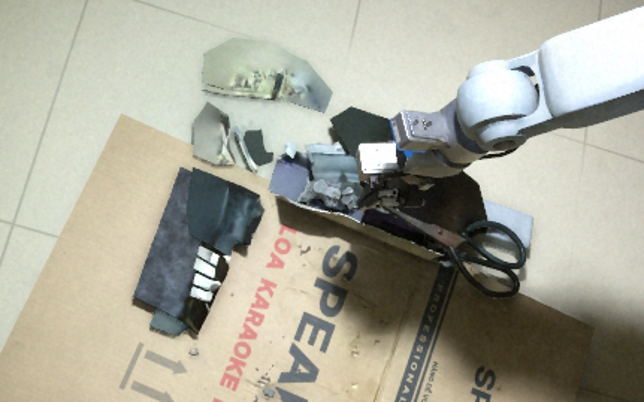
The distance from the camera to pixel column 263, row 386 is 1.75 meters.
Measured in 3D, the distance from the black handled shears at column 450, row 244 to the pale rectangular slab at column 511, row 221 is 0.12 meters.
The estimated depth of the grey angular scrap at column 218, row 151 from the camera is 1.86 meters.
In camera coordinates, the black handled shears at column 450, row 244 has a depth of 1.86 meters.
